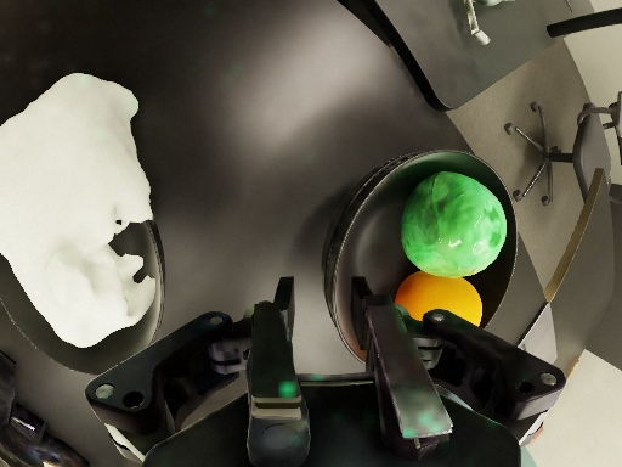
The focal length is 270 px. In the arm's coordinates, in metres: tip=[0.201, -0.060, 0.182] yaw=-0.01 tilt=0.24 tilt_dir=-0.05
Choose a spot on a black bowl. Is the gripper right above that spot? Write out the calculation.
Black bowl: pixel (333, 234)
Going straight down, the gripper lands at: (292, 249)
Gap right in the picture ≈ 0.014 m
Gap up in the picture ≈ 0.026 m
Picture right, in the arm's axes = (cos(yaw), sin(yaw)) = (cos(-0.01), sin(-0.01)) = (1.000, -0.010)
Picture up, in the arm's axes = (-sin(yaw), cos(yaw)) = (0.010, 1.000)
Move = gap right × picture right + gap up × picture up = 0.014 × (1.000, -0.010) + 0.026 × (0.010, 1.000) = (0.014, 0.026) m
Target = tip + move = (0.201, -0.060) + (0.014, 0.026) = (0.215, -0.034) m
Length of the move = √(0.014² + 0.026²) = 0.030 m
Lined up (within 0.02 m)? 0.030 ≥ 0.02, so no
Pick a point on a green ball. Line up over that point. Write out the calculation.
Green ball: pixel (442, 228)
Going straight down, the gripper lands at: (292, 249)
Gap right in the picture ≈ 0.079 m
Gap up in the picture ≈ 0.032 m
Picture right, in the arm's axes = (cos(yaw), sin(yaw)) = (cos(-0.01), sin(-0.01)) = (1.000, -0.010)
Picture up, in the arm's axes = (-sin(yaw), cos(yaw)) = (0.010, 1.000)
Move = gap right × picture right + gap up × picture up = 0.079 × (1.000, -0.010) + 0.032 × (0.010, 1.000) = (0.079, 0.031) m
Target = tip + move = (0.201, -0.060) + (0.079, 0.031) = (0.280, -0.029) m
Length of the move = √(0.079² + 0.031²) = 0.085 m
Lined up before moving (within 0.02 m)? 0.085 ≥ 0.02, so no
